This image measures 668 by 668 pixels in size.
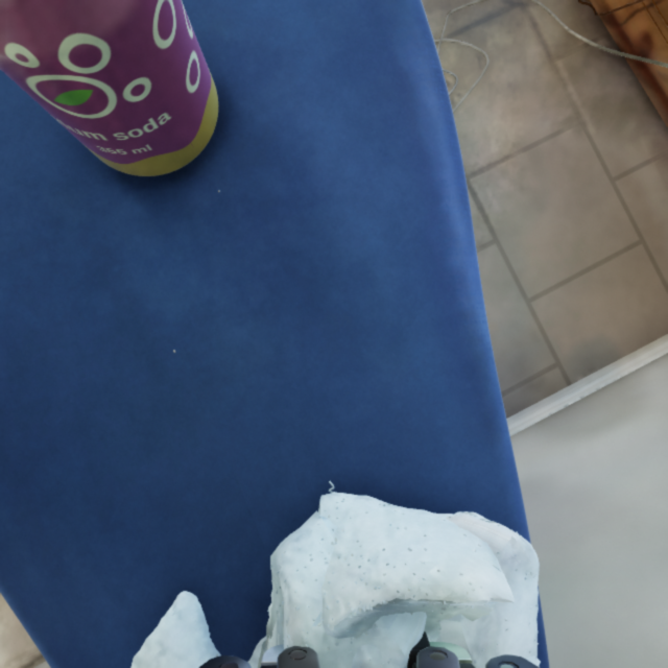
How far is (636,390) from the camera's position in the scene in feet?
3.223

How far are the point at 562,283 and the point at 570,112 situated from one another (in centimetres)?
40.0

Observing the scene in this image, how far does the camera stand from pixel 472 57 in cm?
120.2

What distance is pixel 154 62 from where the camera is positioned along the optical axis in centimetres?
16.7

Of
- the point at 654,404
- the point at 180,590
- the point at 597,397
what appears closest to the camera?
the point at 180,590

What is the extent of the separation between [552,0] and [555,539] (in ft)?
3.969

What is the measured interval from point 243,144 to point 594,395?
103.3cm

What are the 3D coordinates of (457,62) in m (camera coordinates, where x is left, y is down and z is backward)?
(-0.283, -0.622, -1.199)

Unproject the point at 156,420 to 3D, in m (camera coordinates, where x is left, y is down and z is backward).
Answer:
(0.080, 0.039, -0.236)

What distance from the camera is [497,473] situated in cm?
23.7

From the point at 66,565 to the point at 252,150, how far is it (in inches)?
8.06

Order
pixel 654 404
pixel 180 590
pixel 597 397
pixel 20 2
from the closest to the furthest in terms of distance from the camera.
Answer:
1. pixel 20 2
2. pixel 180 590
3. pixel 654 404
4. pixel 597 397

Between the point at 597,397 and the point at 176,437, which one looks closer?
the point at 176,437

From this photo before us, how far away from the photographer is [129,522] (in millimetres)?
233

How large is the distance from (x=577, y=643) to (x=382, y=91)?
477mm

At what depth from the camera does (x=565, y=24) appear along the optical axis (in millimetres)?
1222

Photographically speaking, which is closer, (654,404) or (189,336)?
(189,336)

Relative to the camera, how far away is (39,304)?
23.8 centimetres

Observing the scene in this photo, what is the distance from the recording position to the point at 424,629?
0.166m

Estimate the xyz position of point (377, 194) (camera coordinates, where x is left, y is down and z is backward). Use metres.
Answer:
(-0.020, -0.065, -0.244)

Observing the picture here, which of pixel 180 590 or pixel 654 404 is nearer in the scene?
pixel 180 590

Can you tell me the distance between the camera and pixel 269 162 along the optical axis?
0.800ft

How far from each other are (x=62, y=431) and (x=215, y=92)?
0.542 ft
